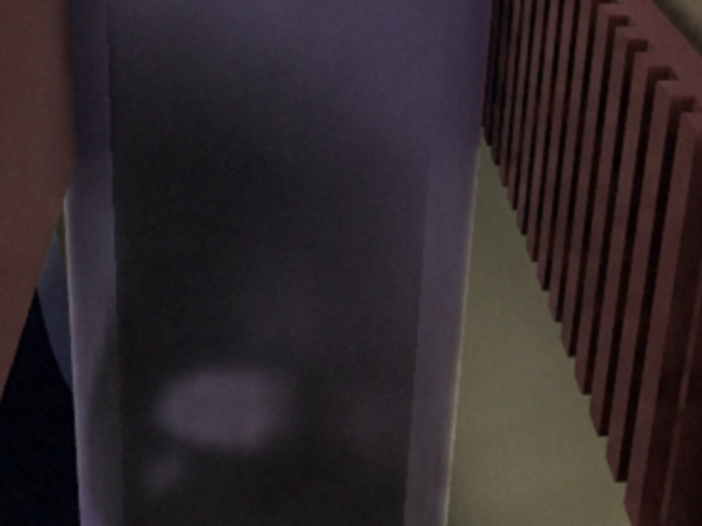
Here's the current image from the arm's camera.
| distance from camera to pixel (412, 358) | 114 mm |
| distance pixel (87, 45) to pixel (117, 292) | 21 mm |
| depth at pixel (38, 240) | 88 mm |
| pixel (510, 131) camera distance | 103 mm |
